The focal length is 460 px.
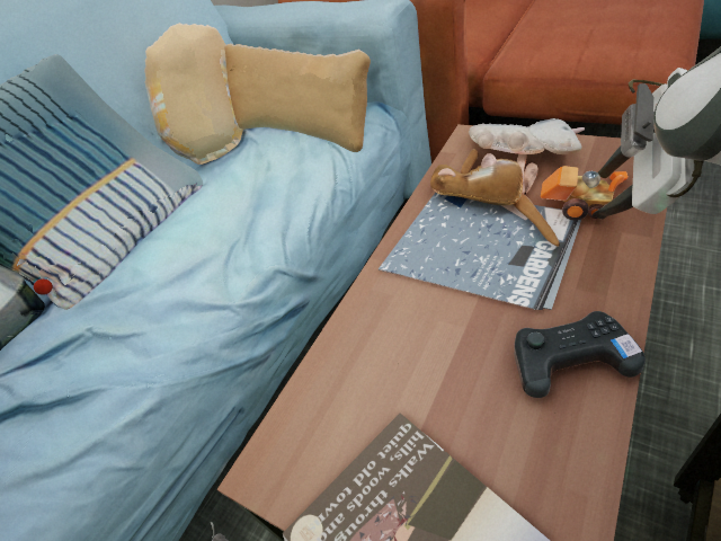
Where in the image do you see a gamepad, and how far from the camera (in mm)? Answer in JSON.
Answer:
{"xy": [555, 352], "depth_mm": 598}

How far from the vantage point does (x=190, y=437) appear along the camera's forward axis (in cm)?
86.2

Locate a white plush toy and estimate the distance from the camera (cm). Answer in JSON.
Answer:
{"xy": [488, 134], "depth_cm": 91.3}

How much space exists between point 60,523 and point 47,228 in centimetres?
53.6

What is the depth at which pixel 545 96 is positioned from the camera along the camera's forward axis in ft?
4.307

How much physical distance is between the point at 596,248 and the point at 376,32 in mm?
801

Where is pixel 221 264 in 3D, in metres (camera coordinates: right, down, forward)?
(-0.297, -0.013, 0.973)

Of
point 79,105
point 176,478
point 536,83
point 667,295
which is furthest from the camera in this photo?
point 536,83

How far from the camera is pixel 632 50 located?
1.265m

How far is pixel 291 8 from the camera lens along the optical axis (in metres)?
1.369

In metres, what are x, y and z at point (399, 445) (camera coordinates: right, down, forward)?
(0.050, 0.224, 0.582)

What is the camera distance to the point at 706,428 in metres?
0.975

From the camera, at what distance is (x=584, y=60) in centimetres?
128.7

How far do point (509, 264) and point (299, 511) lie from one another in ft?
1.605

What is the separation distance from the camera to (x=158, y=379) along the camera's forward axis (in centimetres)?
79.8

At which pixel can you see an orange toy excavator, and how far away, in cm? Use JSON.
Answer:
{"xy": [577, 206], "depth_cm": 77.7}

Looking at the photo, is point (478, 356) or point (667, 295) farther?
point (667, 295)

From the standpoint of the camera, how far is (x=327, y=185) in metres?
1.121

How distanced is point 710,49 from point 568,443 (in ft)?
7.472

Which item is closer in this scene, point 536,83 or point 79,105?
point 79,105
